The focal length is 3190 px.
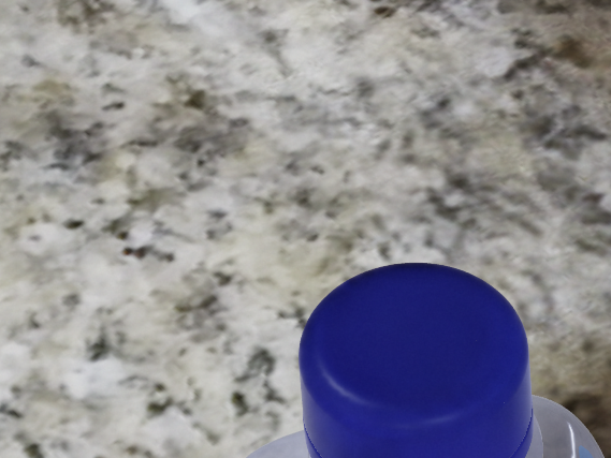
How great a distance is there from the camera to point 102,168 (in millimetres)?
697

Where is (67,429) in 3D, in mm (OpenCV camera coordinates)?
(-48, 41, 646)

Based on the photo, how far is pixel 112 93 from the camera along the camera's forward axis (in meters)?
0.71

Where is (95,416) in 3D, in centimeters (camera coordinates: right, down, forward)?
(-4.3, 3.8, 64.7)

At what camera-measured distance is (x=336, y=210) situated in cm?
68.3

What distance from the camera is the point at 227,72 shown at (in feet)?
2.35

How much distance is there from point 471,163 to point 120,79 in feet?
0.28

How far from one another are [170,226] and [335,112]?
0.159 feet

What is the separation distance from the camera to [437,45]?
2.350 feet

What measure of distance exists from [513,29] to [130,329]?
12.0 cm

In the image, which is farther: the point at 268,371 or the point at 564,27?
the point at 564,27

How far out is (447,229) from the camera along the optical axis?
2.221ft

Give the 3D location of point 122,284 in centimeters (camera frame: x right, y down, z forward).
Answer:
(-3.9, 1.2, 67.2)

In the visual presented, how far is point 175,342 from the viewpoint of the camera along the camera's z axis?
0.66 meters

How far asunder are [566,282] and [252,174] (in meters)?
0.07

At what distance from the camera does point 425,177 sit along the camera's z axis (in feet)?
2.26

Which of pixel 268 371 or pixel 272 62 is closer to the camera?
pixel 268 371

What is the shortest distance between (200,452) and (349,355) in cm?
23.0

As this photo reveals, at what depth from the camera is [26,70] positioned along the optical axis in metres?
0.72

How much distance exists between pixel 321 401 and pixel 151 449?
233 mm
